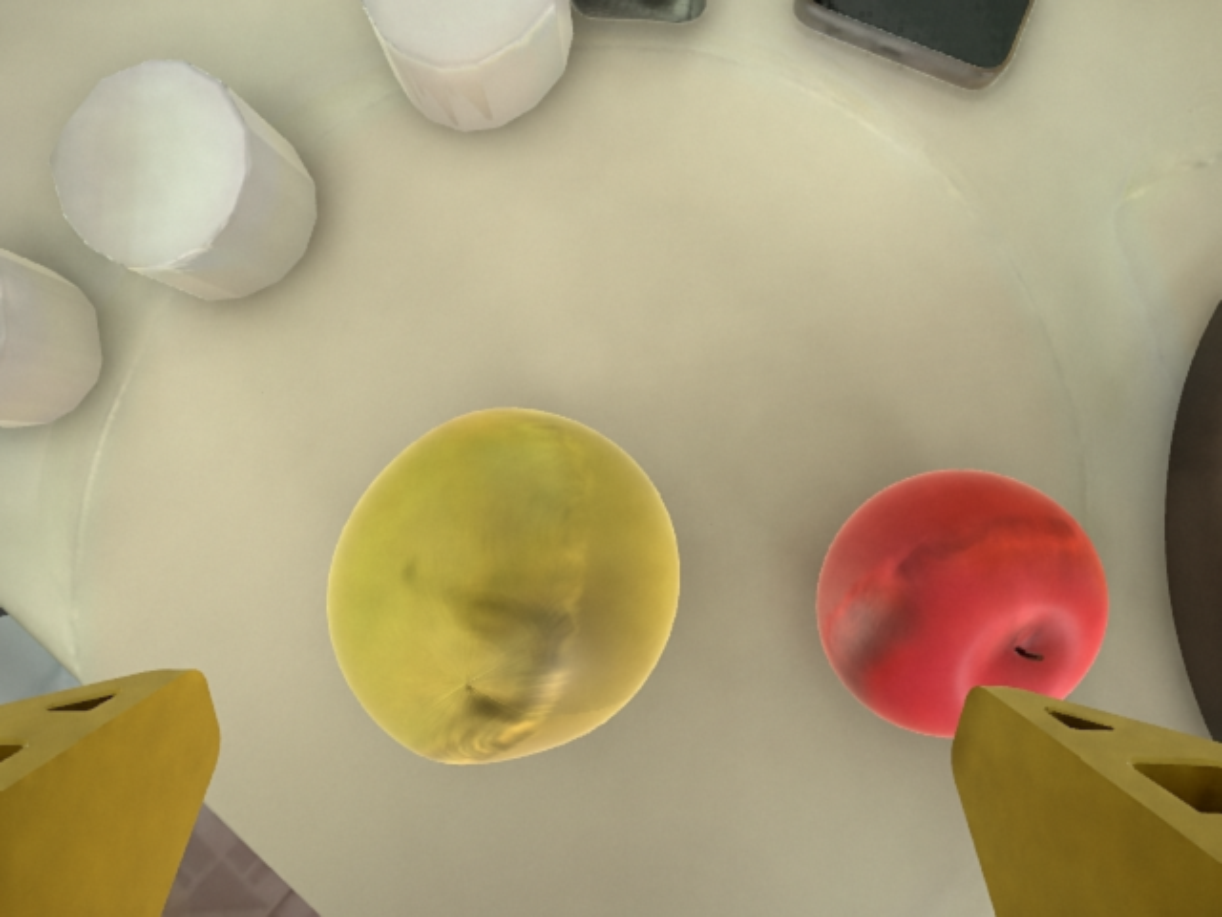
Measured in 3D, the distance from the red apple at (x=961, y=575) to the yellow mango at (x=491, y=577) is 4 inches.
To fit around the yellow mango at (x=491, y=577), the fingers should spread 3 inches.
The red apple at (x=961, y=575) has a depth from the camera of 7 inches.
